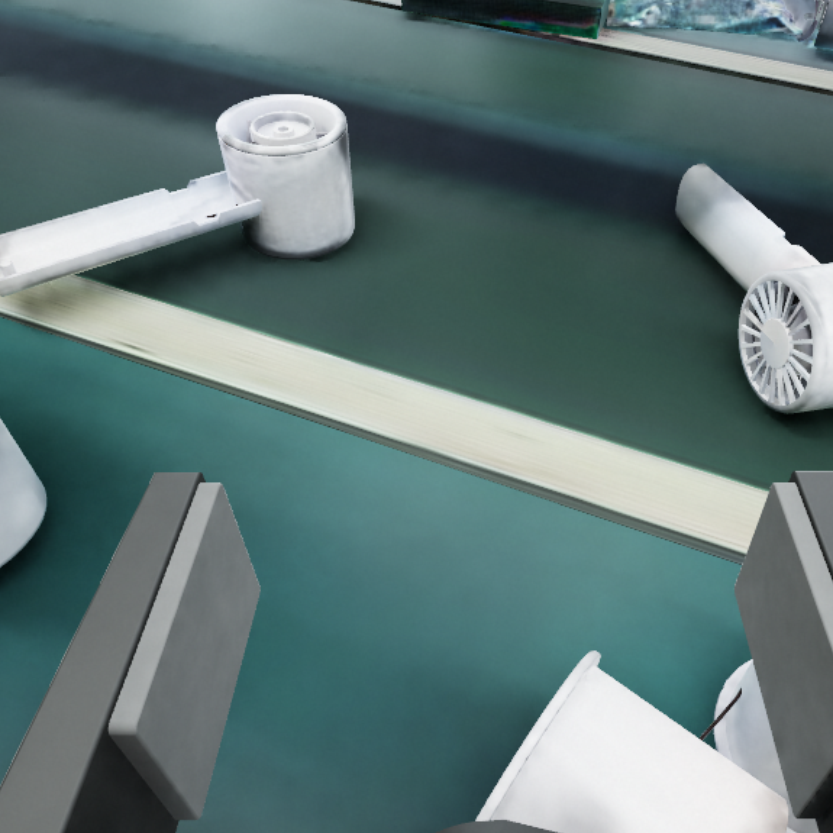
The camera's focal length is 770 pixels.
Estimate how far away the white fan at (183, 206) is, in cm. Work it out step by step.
True span: about 13.7 cm
Endpoints: (27, 226), (351, 186)
Span in pixels = sqrt((351 - 27)^2 + (226 - 186)^2) = 326 px
Distance = focal length * true span / span in pixels = 770 * 13.7 / 326 = 32.4 cm
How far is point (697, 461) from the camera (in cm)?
29.2
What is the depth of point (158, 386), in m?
0.299
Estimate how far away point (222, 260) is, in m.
0.366
